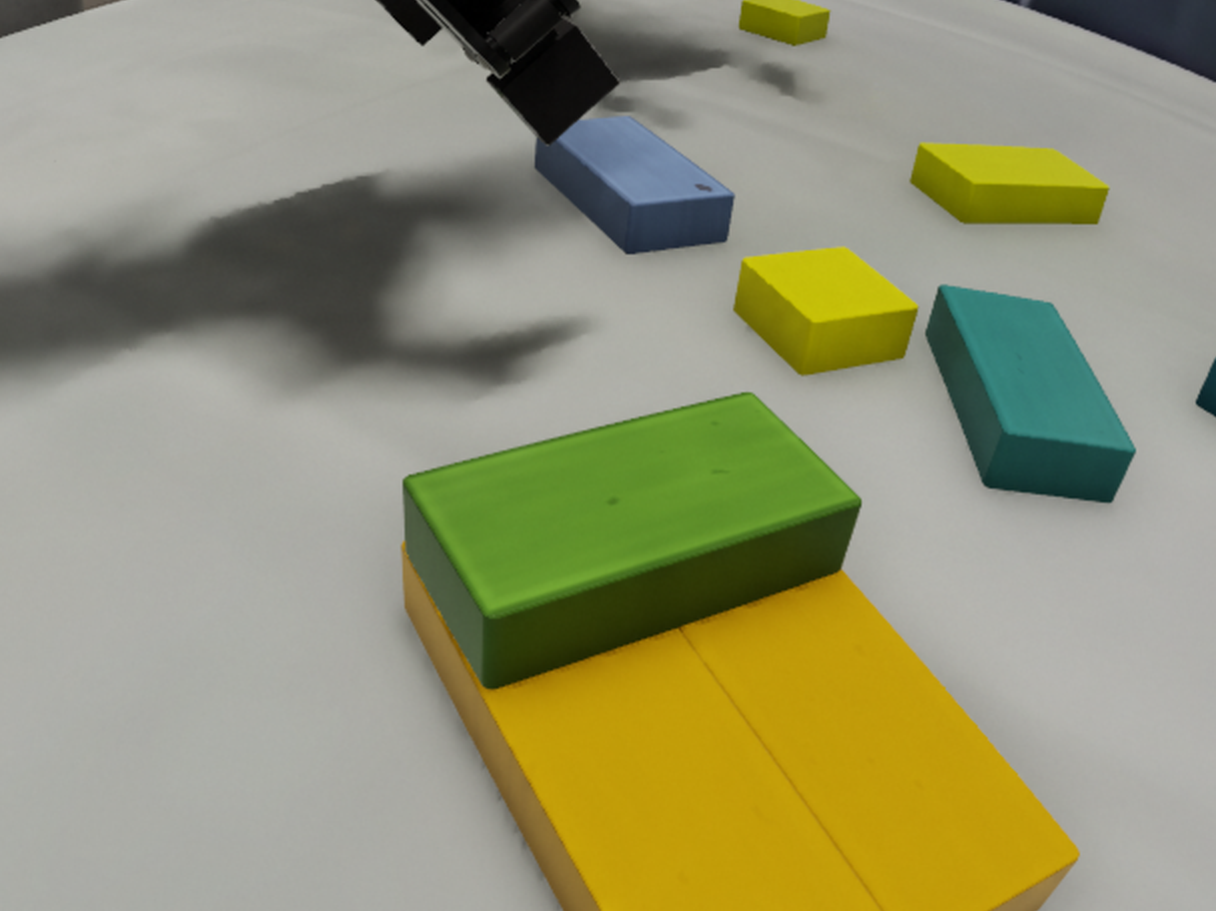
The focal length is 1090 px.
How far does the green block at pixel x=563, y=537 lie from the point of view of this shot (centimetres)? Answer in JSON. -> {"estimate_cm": 14.5}
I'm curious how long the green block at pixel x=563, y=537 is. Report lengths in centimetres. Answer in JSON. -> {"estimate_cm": 6.1}
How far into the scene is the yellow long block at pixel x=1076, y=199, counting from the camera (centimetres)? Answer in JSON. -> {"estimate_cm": 30.6}
